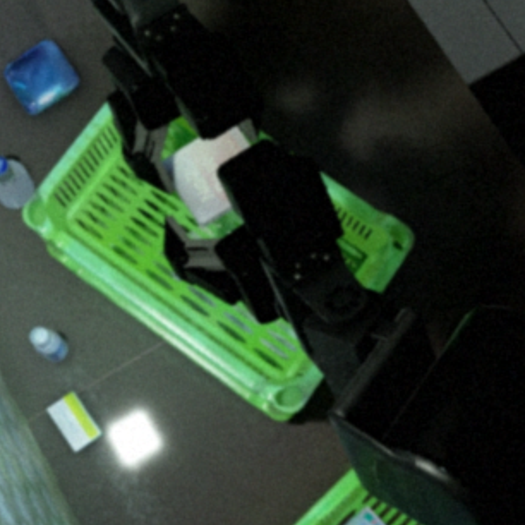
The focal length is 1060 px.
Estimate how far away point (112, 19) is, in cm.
76.7
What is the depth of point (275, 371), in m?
0.961
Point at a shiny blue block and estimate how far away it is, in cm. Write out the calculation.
Position in the image: (42, 69)
Endpoints: (15, 94), (66, 60)
Size in the image = sqrt((66 - 15)^2 + (94 - 60)^2) = 61 px
Real size: about 6.9 cm
Depth = focal length * real size / size in the image = 1060 * 6.9 / 61 = 119.9 cm
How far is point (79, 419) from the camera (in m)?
1.082
